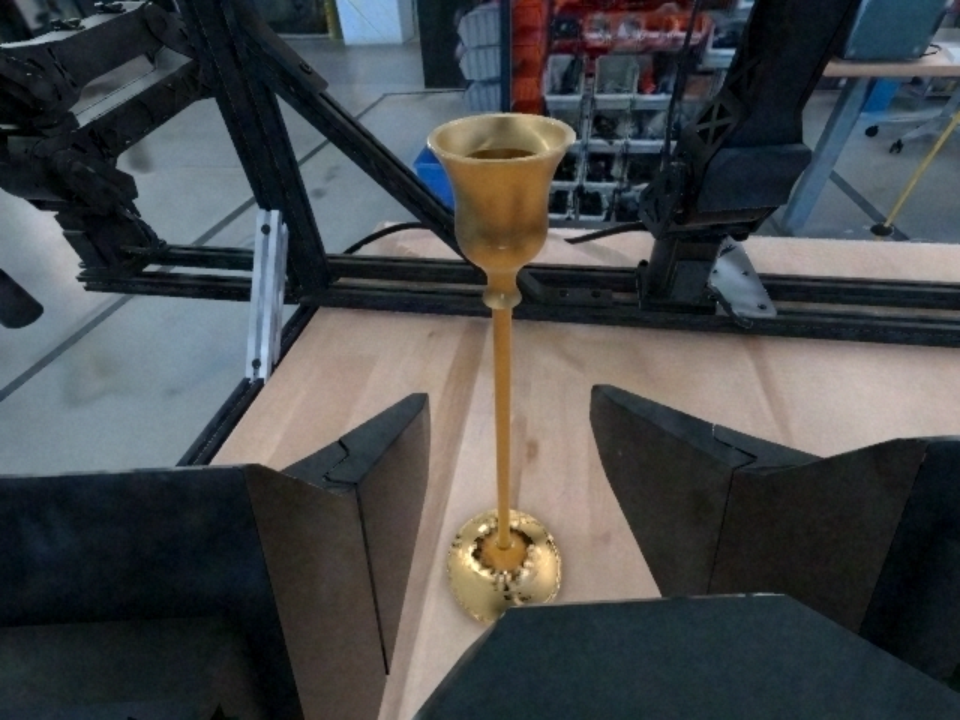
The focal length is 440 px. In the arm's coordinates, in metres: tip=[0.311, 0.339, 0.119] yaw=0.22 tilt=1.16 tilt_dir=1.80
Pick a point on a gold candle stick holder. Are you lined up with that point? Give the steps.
Gold candle stick holder: at (510, 554)
Spot straight below the gripper: (507, 624)
Error right in the image ≈ 0.004 m
Error up in the image ≈ 0.028 m
Image right, in the arm's axes = (cos(yaw), sin(yaw)) = (cos(0.22), sin(0.22)) = (0.976, 0.218)
Image up, in the arm's axes = (-sin(yaw), cos(yaw)) = (-0.218, 0.976)
Move = error right × image right + error up × image up = 0.004 × (0.976, 0.218) + 0.028 × (-0.218, 0.976) = (-0.002, 0.028) m
Target = tip + move = (0.311, 0.339) + (-0.002, 0.028) = (0.309, 0.367) m
Length of the move = √((-0.002)² + 0.028²) = 0.028 m
Lined up (within 0.02 m)? 0.028 ≥ 0.02, so no
